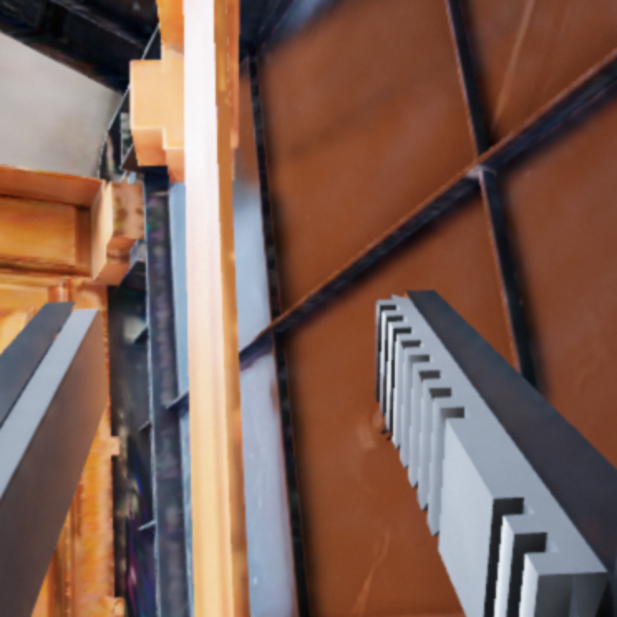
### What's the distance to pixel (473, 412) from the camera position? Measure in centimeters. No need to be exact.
6cm

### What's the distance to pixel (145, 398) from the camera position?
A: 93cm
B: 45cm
B: 45cm

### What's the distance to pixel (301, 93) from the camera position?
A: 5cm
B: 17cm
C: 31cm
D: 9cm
C: 31cm

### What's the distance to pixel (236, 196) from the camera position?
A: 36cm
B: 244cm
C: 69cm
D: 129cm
A: 36cm

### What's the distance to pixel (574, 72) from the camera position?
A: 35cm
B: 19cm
B: 19cm

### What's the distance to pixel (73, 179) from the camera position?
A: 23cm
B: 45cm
B: 45cm

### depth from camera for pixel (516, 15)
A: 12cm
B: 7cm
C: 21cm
C: 21cm

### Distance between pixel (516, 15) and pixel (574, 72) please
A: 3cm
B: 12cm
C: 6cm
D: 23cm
A: 3cm

